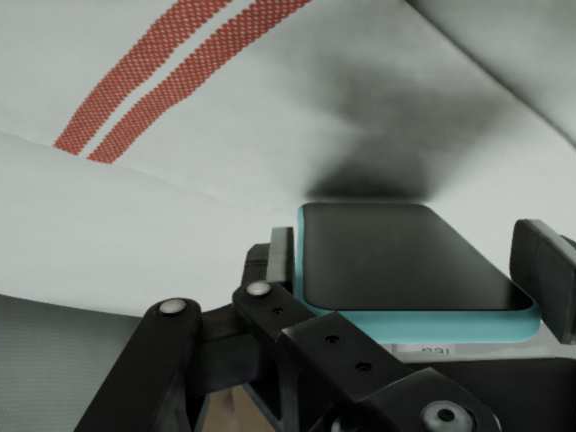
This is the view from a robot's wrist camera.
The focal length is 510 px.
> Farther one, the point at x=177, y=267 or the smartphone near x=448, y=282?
The point at x=177, y=267
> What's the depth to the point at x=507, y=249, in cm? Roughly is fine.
36 centimeters
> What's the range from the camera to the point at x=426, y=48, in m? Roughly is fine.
0.15 meters
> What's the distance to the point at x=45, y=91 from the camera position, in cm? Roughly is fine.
18 centimeters
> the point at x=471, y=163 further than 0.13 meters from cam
Yes
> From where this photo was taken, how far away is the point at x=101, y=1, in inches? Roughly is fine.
5 inches
